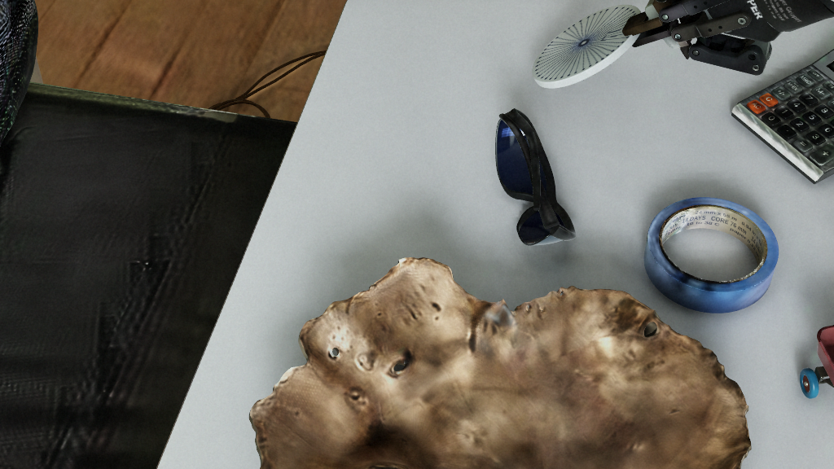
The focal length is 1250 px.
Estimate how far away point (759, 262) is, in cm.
93.8
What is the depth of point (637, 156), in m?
1.026
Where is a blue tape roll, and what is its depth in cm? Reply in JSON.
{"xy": [753, 289], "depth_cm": 90.3}
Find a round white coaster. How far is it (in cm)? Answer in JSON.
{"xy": [557, 64], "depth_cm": 103.8}
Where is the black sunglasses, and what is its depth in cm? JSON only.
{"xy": [513, 164], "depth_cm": 100.7}
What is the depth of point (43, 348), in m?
1.164
